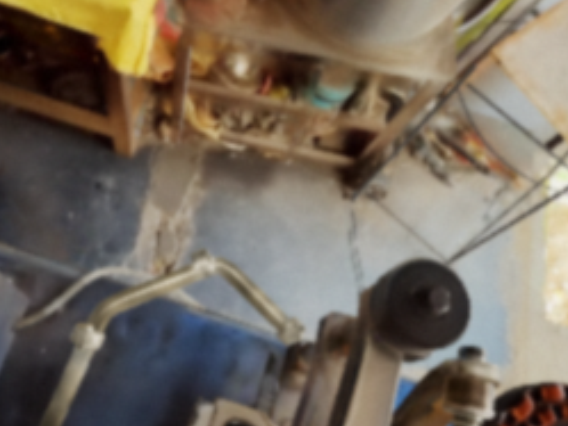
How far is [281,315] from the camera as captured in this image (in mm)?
186

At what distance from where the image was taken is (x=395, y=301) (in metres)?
0.176

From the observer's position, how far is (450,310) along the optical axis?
0.590 ft

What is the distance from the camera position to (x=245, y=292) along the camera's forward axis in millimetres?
185

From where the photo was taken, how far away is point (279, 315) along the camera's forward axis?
0.609 feet

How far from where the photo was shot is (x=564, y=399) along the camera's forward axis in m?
0.374

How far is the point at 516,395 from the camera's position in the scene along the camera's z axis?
36.6cm

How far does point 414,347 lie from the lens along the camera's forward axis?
175 millimetres

